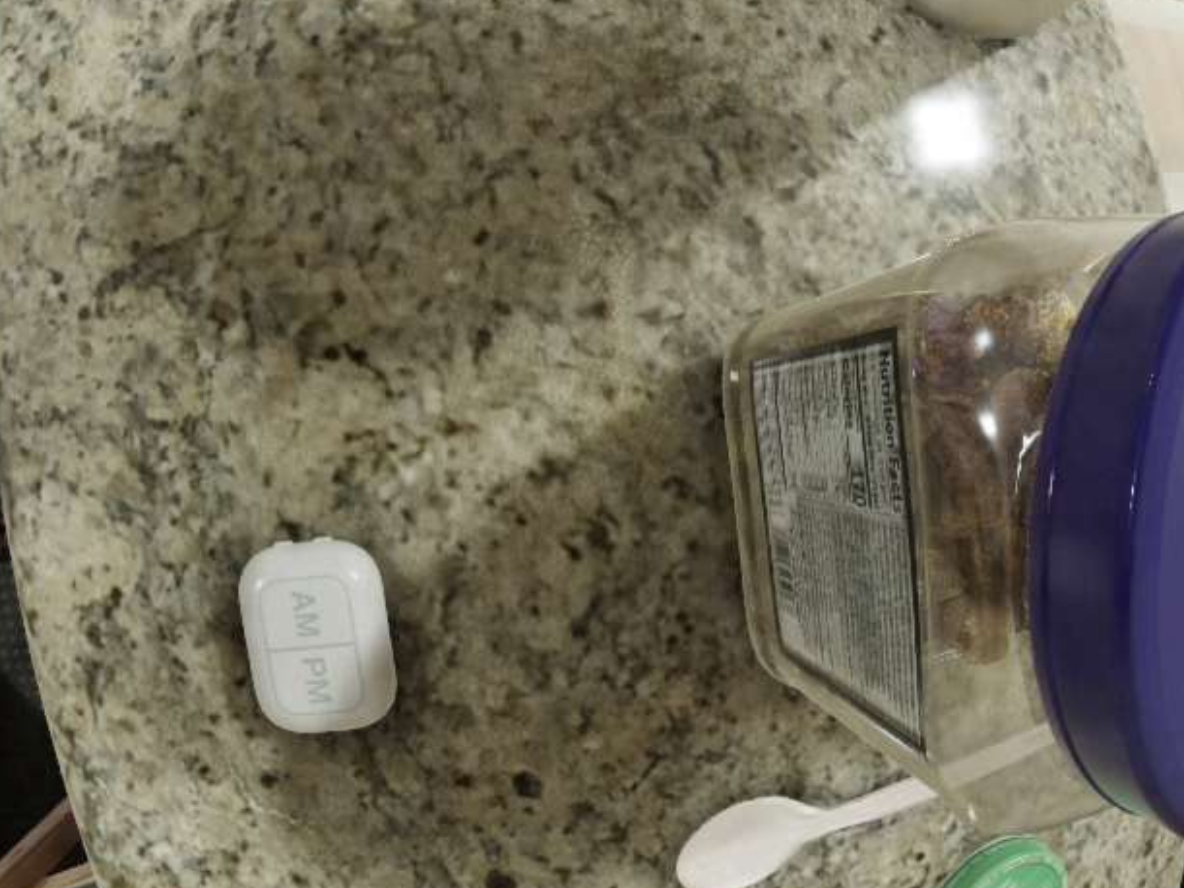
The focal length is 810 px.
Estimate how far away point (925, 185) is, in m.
0.257
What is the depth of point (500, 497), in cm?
25.2
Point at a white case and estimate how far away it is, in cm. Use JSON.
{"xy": [322, 611], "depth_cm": 22.9}
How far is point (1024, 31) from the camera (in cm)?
25.2
